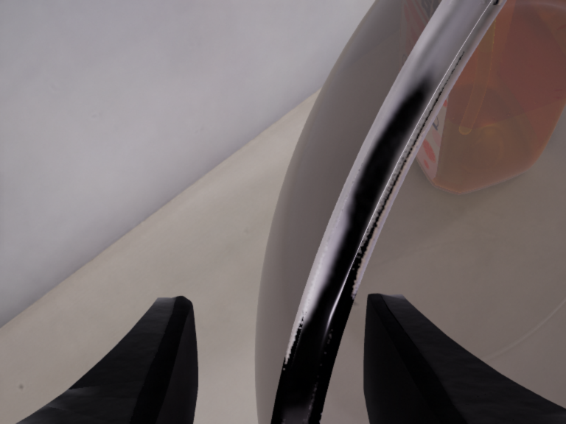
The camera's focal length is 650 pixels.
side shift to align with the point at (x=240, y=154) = Left by 0.021 m.
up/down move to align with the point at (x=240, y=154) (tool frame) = Down by 0.062 m.
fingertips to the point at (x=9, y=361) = 0.340 m.
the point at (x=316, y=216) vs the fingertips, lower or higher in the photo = Higher.
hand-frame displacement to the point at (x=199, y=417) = Left by 0.044 m; down by 0.181 m; forward by 0.203 m.
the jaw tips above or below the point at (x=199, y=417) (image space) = Above.
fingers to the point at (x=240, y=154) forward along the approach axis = 0.328 m.
